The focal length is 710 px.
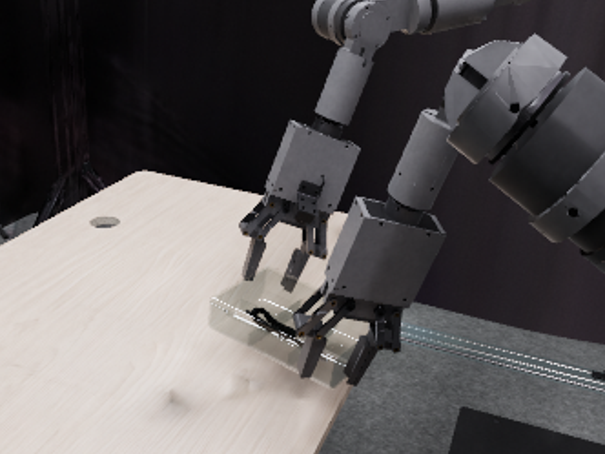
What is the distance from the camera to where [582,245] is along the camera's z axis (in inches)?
13.49

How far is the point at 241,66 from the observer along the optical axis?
2313mm

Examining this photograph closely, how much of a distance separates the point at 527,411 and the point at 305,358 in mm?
1259

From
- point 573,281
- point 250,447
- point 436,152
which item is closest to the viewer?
point 436,152

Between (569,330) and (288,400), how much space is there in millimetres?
1584

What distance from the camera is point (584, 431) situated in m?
1.777

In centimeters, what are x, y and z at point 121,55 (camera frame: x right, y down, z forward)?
(-61.3, -57.9, 244.2)

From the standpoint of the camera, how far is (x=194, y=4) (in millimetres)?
2301

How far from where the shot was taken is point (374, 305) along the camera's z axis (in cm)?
74.2

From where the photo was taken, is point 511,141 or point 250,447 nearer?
point 511,141

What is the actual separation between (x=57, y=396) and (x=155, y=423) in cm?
12.2

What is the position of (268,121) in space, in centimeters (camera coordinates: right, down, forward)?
(-10.9, -34.2, 232.2)

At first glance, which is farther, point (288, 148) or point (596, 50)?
point (596, 50)

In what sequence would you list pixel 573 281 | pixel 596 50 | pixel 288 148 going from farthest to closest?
pixel 573 281 > pixel 596 50 > pixel 288 148

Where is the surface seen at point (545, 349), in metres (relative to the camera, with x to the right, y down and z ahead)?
(0.728, 0.366, 2.109)

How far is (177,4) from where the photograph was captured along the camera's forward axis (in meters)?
2.318

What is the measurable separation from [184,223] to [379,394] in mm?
859

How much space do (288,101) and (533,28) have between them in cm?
76.1

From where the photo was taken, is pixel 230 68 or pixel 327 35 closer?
pixel 327 35

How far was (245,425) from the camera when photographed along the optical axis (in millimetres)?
778

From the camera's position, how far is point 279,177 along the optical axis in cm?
89.5

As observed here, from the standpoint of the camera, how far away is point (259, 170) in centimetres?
238.3

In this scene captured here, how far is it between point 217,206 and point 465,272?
3.758ft
